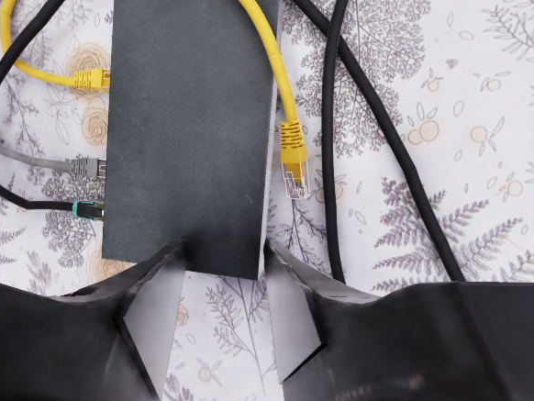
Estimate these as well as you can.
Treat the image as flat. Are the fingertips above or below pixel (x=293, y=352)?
Above

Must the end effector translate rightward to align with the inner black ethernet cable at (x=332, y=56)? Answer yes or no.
Yes

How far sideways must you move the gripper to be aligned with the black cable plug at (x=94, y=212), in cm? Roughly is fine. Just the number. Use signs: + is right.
-8

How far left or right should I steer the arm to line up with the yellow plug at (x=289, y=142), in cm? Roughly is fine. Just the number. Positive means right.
3

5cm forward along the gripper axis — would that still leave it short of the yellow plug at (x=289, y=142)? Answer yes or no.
No

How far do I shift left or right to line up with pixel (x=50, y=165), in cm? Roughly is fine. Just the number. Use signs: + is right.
-12

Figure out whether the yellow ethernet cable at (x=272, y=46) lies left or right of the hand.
right

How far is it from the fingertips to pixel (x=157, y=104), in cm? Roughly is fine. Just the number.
8

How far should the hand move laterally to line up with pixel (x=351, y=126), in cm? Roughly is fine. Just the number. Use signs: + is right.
7

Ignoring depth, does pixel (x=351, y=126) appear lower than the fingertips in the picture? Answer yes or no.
No

